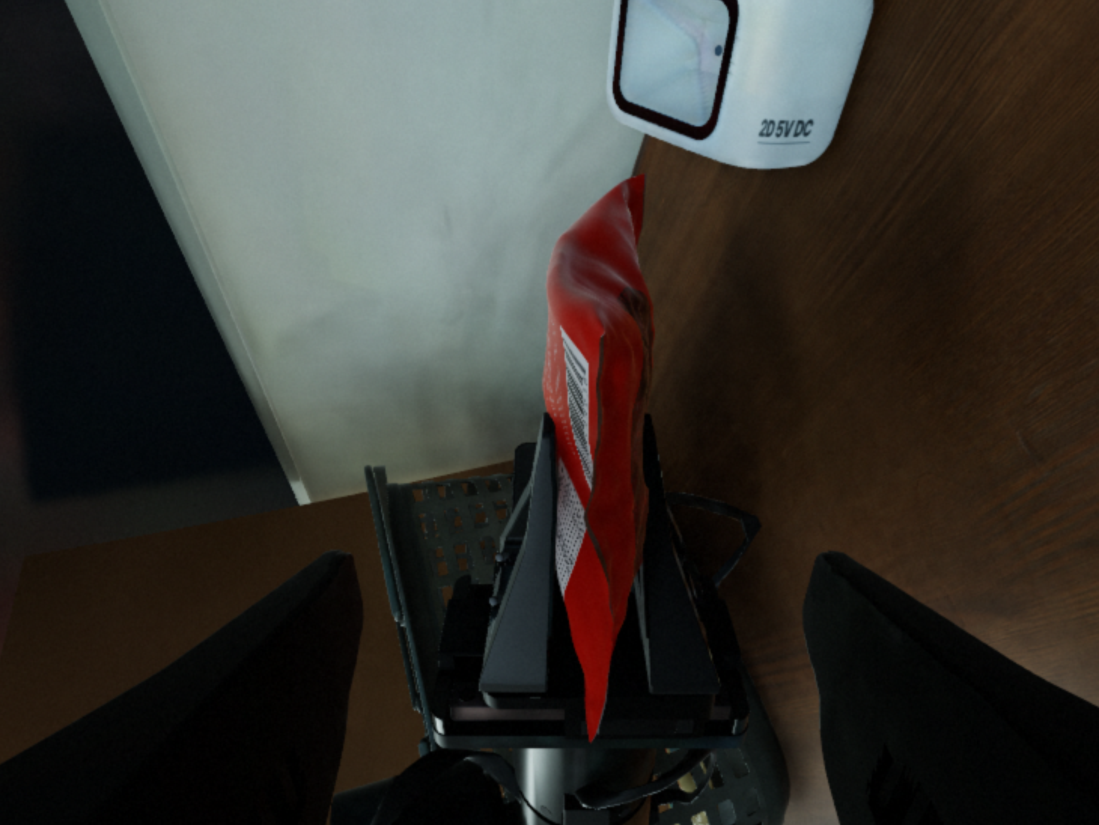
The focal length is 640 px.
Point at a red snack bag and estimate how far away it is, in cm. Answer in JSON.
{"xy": [595, 470], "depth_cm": 12.0}
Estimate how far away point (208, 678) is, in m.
0.064
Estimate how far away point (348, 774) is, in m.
0.788
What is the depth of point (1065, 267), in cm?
25.5
